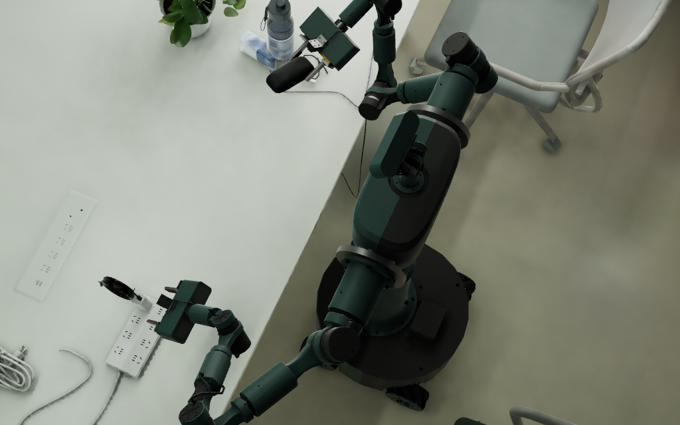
Q1. Say the depth of the white coiled cable located at <14, 356>.
A1. 2.47 meters

Q2. How far is the black case located at <275, 80> from where the picture was taken?
A2. 2.44 meters

Q3. Determine the additional camera distance of point <548, 58> over point <55, 402>.
A3. 0.72 meters

